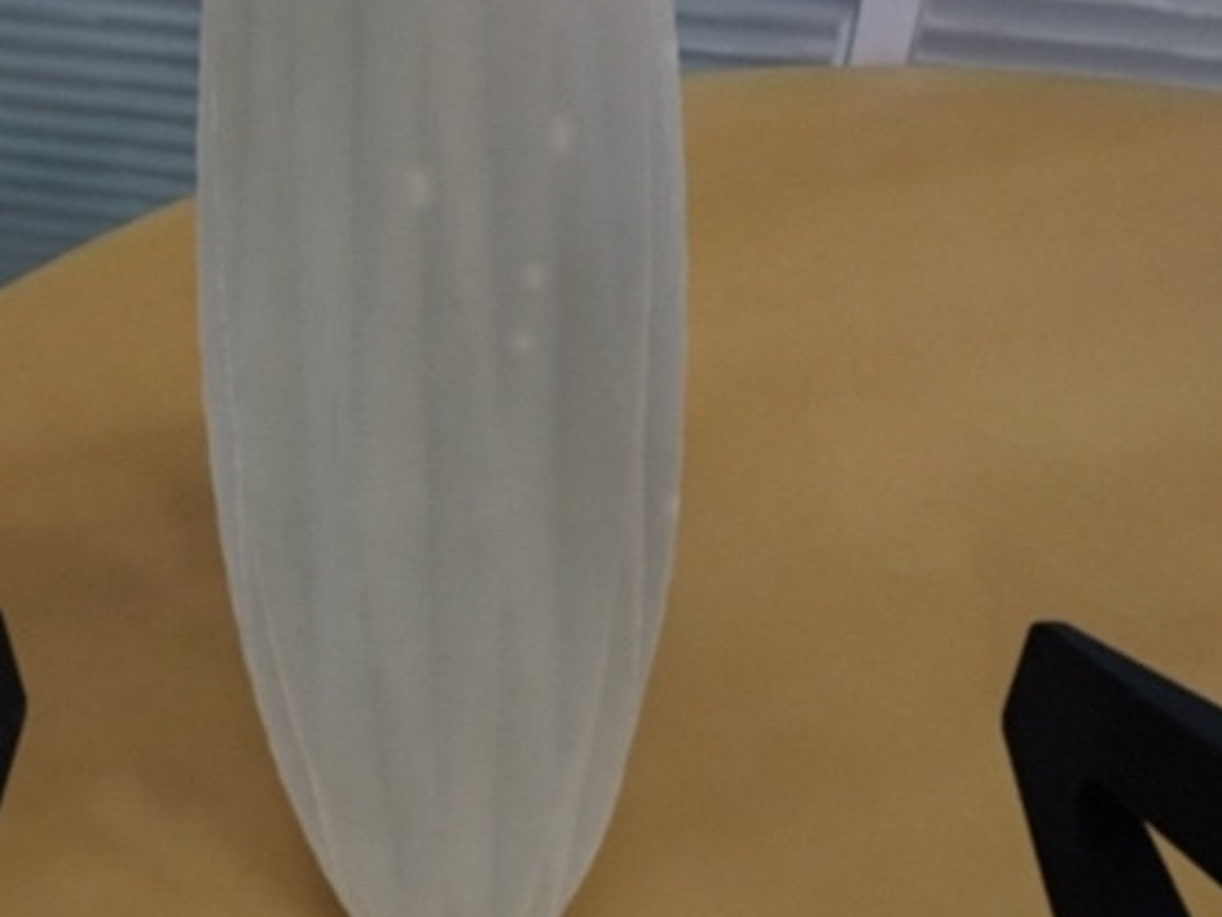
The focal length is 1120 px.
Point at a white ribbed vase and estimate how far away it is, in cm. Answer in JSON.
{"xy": [394, 82], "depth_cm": 11.0}
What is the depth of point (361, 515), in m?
0.138
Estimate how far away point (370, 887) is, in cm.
20.0
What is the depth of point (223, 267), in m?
0.132
